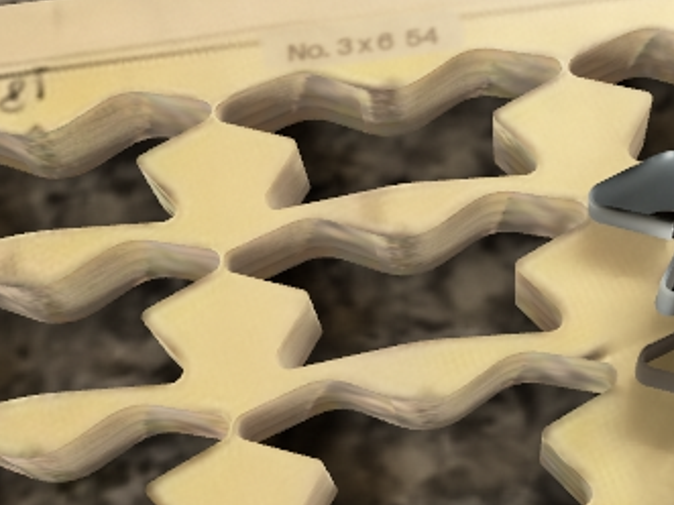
In camera coordinates, point (186, 66) has a depth of two hundred twenty-nine millimetres.
Taking depth into account, point (638, 200) and point (567, 426) are forty-five millimetres apart.
Along the camera's viewing axis, point (638, 200) is two hundred sixteen millimetres out.
The z-distance from the camera to point (267, 385) is two hundred four millimetres.
Looking through the camera, point (159, 102) is about two hundred thirty-one millimetres away.
Point (567, 426) lies at roughly one hundred ninety-five millimetres from the camera.
